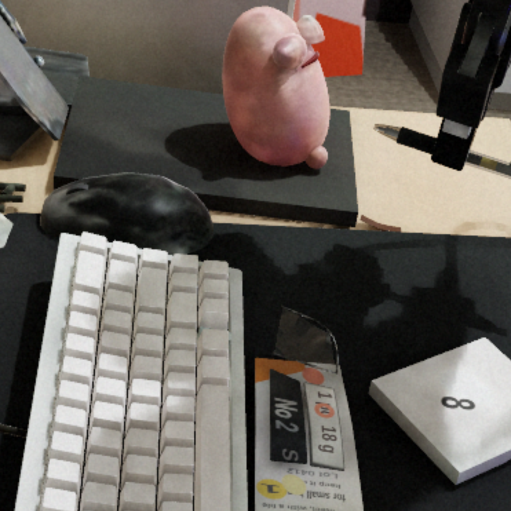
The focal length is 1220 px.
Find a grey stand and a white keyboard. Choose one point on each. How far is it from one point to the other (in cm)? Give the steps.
Grey stand: pixel (33, 99), depth ≈ 85.6 cm
White keyboard: pixel (126, 362), depth ≈ 67.0 cm
Gap across the image ≈ 20.5 cm
Depth gap = 85.6 − 67.0 = 18.6 cm
Straight-line distance = √(gap across the image² + depth gap²) = √(20.5² + 18.6²) = 27.7 cm
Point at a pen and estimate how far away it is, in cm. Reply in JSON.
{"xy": [485, 163], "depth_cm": 77.4}
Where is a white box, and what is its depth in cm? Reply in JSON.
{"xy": [446, 400], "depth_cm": 72.7}
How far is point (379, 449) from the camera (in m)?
0.704
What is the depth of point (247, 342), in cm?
75.8
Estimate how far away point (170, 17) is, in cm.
105.7
